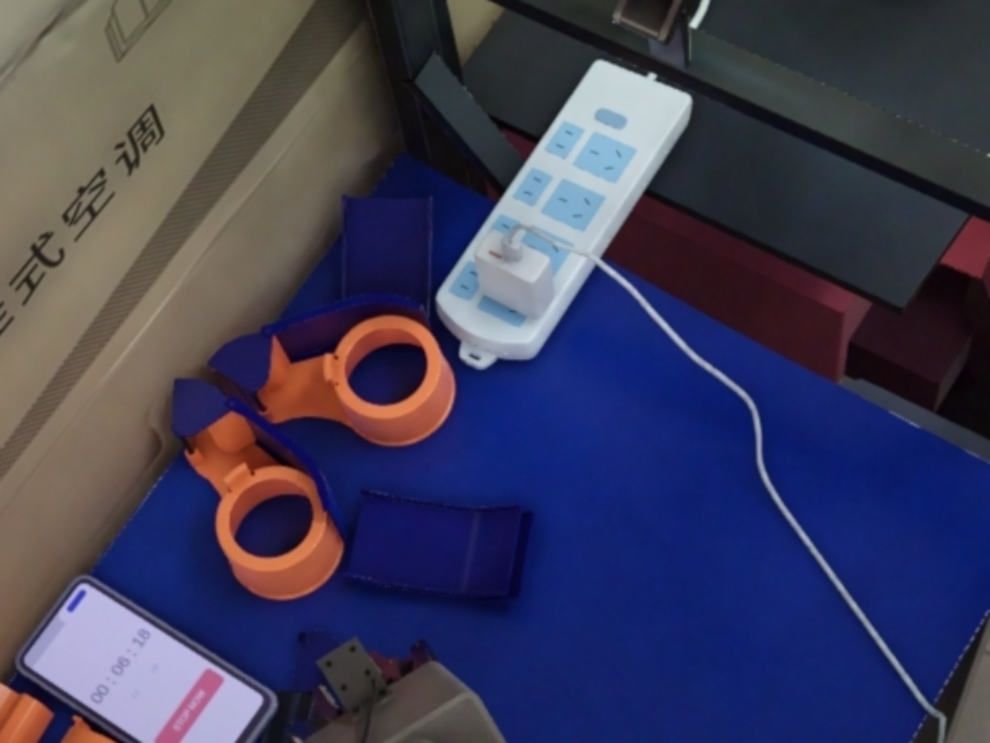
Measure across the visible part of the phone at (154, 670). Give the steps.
Real size ≈ 8.1 cm
Opposite edges: (112, 734), (180, 632)
Apparent size = √((180 − 112)² + (734 − 632)²) = 123 px
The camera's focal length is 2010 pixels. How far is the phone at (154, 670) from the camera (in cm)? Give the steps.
Distance from the camera = focal length × real size / apparent size = 2010 × 8.1 / 123 = 132.4 cm
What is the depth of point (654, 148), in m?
1.419
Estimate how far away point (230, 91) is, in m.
1.256
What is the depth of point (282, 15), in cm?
126.3
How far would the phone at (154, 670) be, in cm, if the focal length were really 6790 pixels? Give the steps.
Distance from the camera = focal length × real size / apparent size = 6790 × 8.1 / 123 = 447.1 cm
